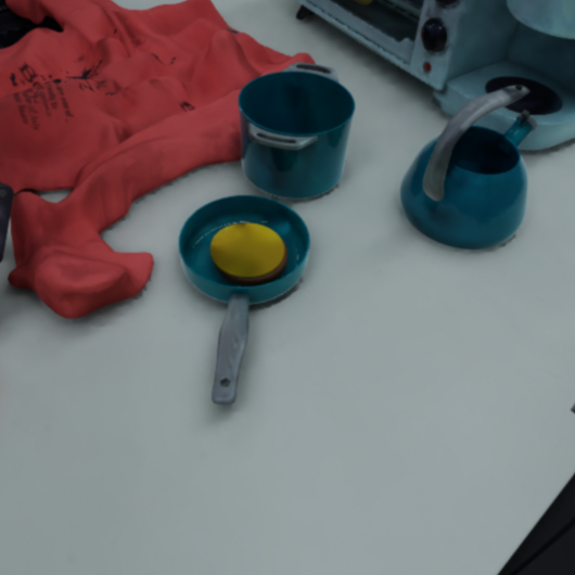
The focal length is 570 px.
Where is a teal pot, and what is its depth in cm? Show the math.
Pixel: (293, 162)
Edges: (240, 130), (351, 130)
Size in the image = 351 - 240 = 111 px
True size ≈ 10.6 cm
Distance = focal length · true size / size in the image = 570 · 10.6 / 111 = 54.4 cm
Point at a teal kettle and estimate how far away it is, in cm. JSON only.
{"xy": [483, 165], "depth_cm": 61.0}
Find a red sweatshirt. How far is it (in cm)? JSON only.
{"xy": [49, 129], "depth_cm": 57.9}
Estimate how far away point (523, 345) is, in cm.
47.2
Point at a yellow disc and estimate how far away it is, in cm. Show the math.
Pixel: (228, 245)
Edges: (210, 250), (283, 250)
Size in the image = 283 - 210 = 73 px
True size ≈ 6.4 cm
Distance = focal length · true size / size in the image = 570 · 6.4 / 73 = 50.0 cm
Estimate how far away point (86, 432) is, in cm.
40.1
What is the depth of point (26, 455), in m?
0.388
